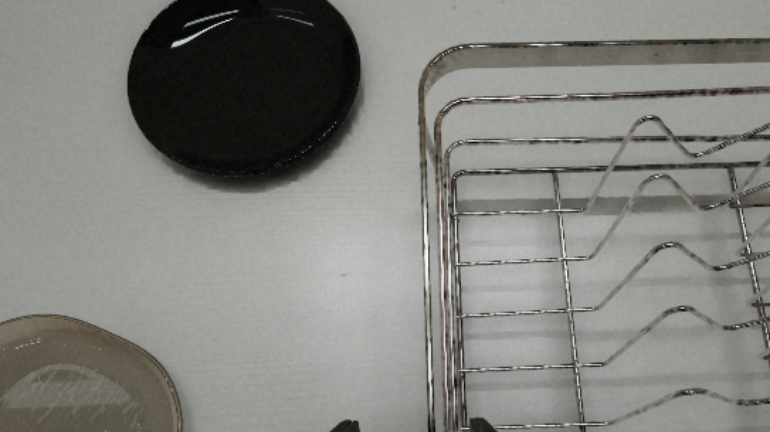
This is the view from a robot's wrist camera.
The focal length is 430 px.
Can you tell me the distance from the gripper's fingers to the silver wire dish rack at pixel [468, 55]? 148 millimetres
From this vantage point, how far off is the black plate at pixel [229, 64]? 305 millimetres
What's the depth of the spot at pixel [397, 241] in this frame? 281 millimetres
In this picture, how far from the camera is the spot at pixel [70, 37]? 311 millimetres
